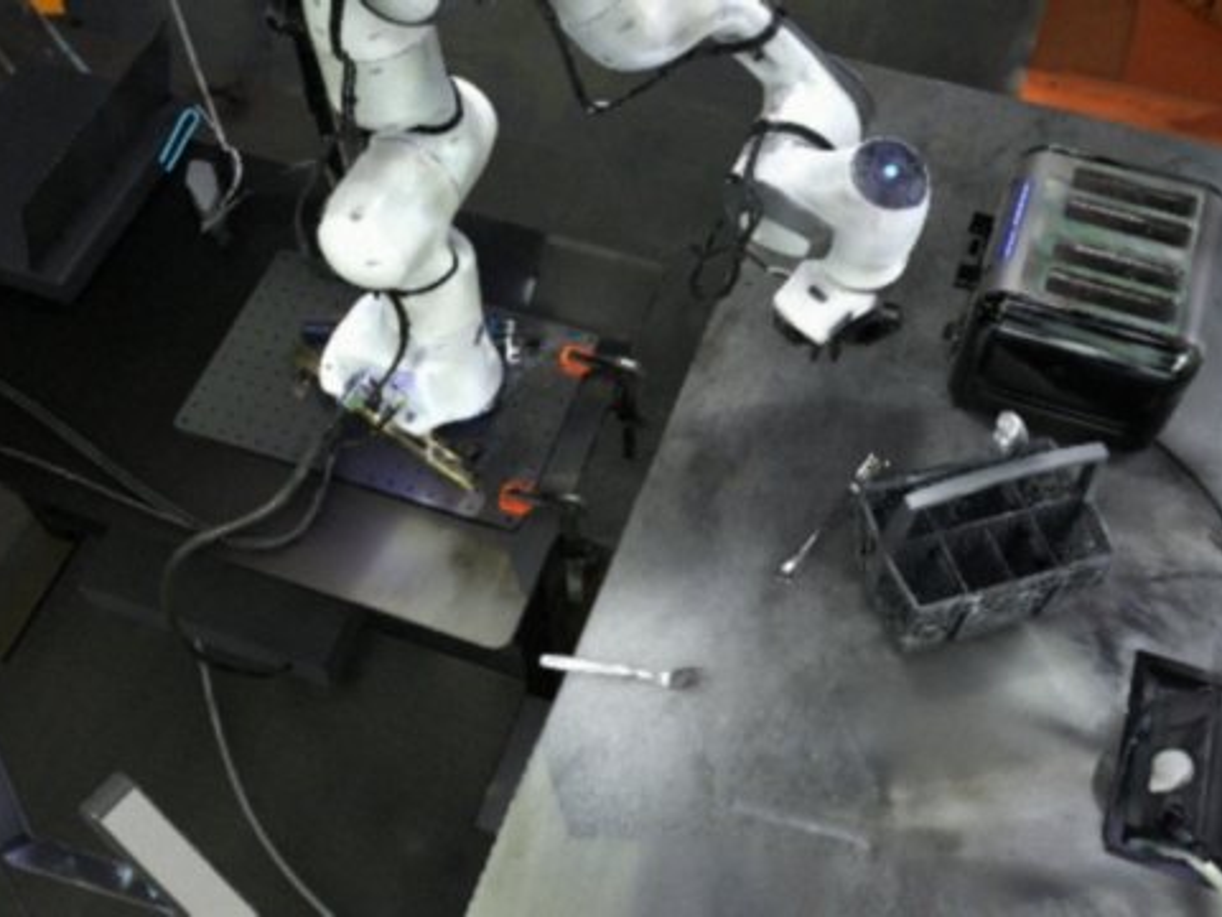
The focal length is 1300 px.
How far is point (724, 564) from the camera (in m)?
1.446
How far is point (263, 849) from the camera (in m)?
2.249
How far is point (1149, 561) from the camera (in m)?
1.436
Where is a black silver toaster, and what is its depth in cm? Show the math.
Location: (1139, 304)
Endpoints: (1051, 430), (1118, 160)
Size in pixels = √((1118 − 1051)² + (430 − 160)²) = 278 px
Actual size ≈ 31.8 cm
Distance = focal length × actual size ÷ size in pixels = 1300 × 31.8 ÷ 278 = 148.7 cm
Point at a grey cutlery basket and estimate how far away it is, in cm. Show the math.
Location: (1019, 541)
Endpoints: (861, 576), (1096, 509)
Size in pixels = √((1096 − 861)² + (576 − 509)²) = 244 px
Actual size ≈ 24.9 cm
Distance = focal length × actual size ÷ size in pixels = 1300 × 24.9 ÷ 244 = 132.7 cm
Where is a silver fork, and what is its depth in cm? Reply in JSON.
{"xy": [780, 574], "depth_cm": 143.4}
